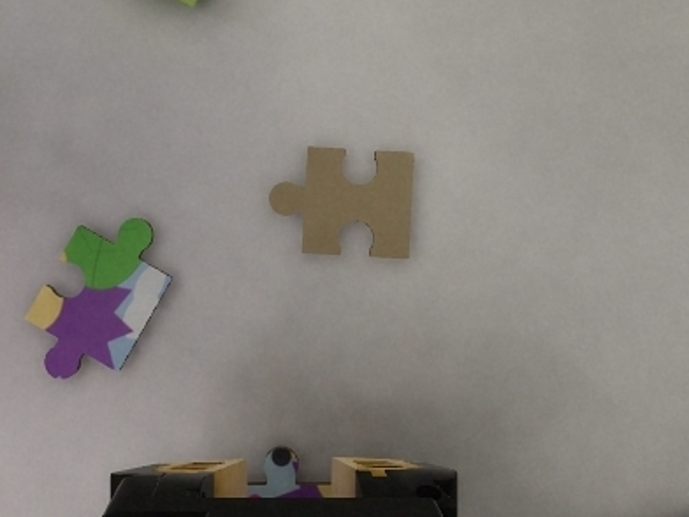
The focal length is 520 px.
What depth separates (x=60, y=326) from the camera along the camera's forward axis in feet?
0.65

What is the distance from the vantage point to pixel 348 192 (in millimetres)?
204

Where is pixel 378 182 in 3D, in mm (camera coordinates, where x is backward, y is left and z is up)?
(-205, -12, 32)

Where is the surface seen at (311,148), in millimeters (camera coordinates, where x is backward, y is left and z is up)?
(-202, 14, 45)

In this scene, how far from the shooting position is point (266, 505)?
0.11 meters

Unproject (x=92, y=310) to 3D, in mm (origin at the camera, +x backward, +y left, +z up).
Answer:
(-198, 100, -19)

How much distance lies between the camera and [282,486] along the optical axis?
0.21m

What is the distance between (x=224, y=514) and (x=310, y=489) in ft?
0.36

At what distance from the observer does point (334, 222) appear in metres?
0.20

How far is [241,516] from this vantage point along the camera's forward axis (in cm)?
10.7

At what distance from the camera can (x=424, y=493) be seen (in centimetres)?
13.1

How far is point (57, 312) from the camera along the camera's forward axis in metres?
0.20

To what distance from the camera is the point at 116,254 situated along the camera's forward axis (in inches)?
7.76
